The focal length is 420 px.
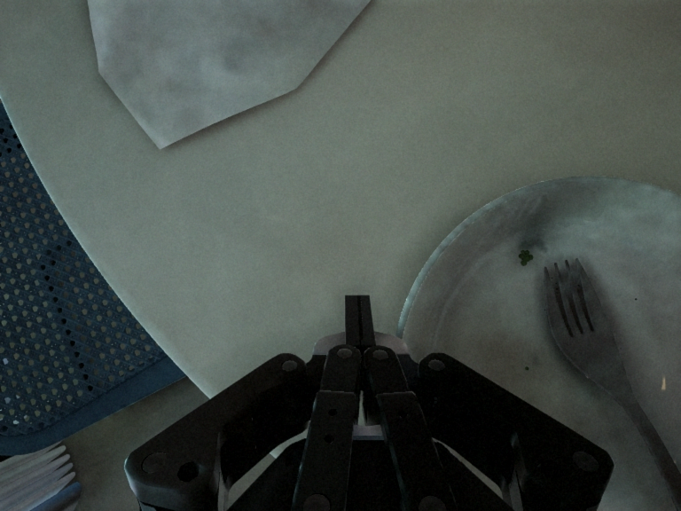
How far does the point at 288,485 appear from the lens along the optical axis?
104mm

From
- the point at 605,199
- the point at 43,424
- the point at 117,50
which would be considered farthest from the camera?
the point at 43,424

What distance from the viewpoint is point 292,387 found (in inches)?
5.35

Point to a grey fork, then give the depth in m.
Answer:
(590, 348), 0.207 m

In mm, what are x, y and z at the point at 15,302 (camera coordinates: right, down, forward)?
(-410, 60, 531)

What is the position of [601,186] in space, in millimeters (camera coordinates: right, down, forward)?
(115, -30, 185)

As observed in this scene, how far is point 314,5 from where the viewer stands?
0.796ft

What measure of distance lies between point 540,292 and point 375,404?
0.13 metres

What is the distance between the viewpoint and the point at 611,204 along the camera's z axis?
19.5 cm

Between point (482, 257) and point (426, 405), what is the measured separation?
3.65 inches

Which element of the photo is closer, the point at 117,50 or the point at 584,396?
the point at 584,396

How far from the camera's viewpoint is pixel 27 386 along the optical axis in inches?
20.34

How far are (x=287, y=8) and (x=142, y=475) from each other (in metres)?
0.24

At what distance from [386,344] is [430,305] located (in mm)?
50

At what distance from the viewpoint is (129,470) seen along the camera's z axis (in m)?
0.11

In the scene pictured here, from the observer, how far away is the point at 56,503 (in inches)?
33.43

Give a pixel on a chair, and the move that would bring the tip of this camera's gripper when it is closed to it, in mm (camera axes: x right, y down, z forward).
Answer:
(21, 434), offset (-393, 190, 318)

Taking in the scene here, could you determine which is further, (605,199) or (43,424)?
(43,424)

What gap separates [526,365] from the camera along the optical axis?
0.21 meters
